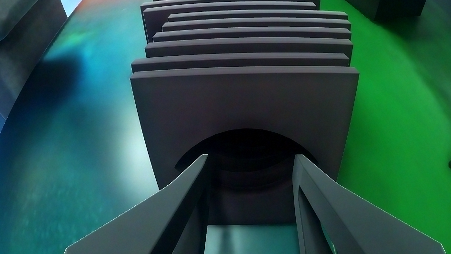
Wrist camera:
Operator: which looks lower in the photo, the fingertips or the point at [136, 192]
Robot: In the photo, the point at [136, 192] appears lower than the fingertips.
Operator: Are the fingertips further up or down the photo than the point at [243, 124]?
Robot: In the photo, the fingertips appear further down.
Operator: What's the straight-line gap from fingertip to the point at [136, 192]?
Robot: 87 mm from the fingertips.
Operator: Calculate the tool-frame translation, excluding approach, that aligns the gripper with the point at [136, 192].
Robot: In the tool frame, pointing the fingers straight at the point at [136, 192] calls for a shift of 73 mm left and 43 mm down.
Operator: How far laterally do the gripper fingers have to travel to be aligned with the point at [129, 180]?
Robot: Around 80 mm left.
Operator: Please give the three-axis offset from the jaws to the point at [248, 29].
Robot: Estimate: 2 mm left, 53 mm up and 28 mm forward.
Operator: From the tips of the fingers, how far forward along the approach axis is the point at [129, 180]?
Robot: 28 mm or so.
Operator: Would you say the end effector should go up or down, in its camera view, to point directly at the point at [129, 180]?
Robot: Down, in the camera frame.
